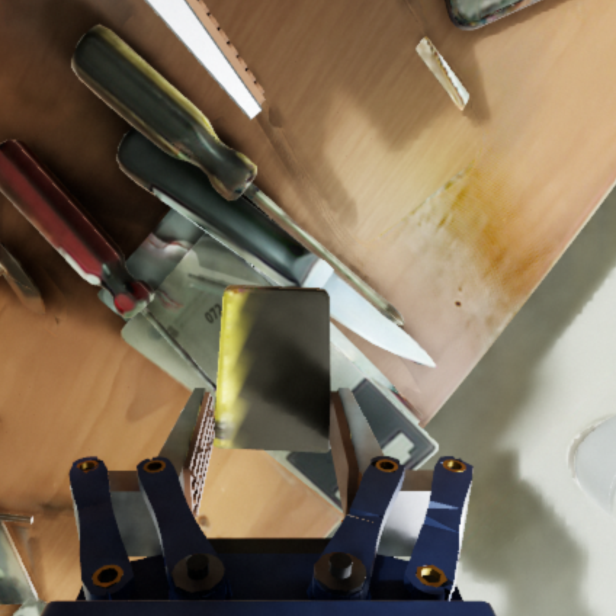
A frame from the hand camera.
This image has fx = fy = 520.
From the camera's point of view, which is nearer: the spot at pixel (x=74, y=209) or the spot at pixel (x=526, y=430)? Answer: the spot at pixel (x=74, y=209)
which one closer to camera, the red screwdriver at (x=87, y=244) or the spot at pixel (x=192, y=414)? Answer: the spot at pixel (x=192, y=414)
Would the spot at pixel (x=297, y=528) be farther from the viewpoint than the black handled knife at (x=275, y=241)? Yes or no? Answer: yes
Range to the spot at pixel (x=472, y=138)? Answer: roughly 0.228 m
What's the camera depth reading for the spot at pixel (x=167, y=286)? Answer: roughly 0.230 m
